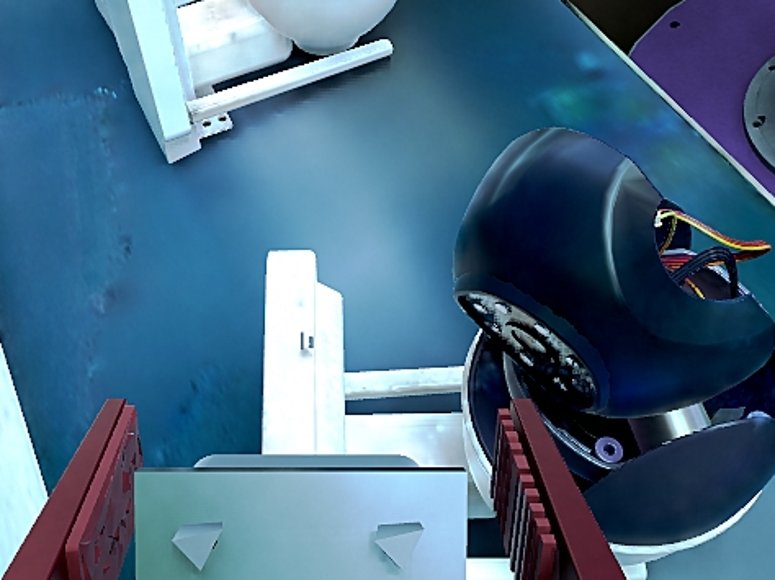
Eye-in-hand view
Operator: Homework: in the wrist camera image, how far above or below the gripper axis is the cover at pixel (600, 286)? Answer in a sentence.
Robot: In the gripper frame, the vertical correction needed to align with the cover at pixel (600, 286) is 0.9 cm up.
Operator: Which side would I find the cover at pixel (600, 286) on relative to my fingers, left or right? Answer in a sentence.
Robot: Relative to my fingers, the cover at pixel (600, 286) is on my right.
Operator: How far must I push the gripper forward so the fingertips line up with the cover at pixel (600, 286)? Answer in a sentence.
Robot: The fingertips would draw even with the cover at pixel (600, 286) after a forward move of 6.2 cm.
Operator: How far are you from the spot at (319, 276)? Measure from the fingertips. Answer in a sentence.
Robot: The gap between the jaw tips and the spot at (319, 276) is about 34.5 cm.
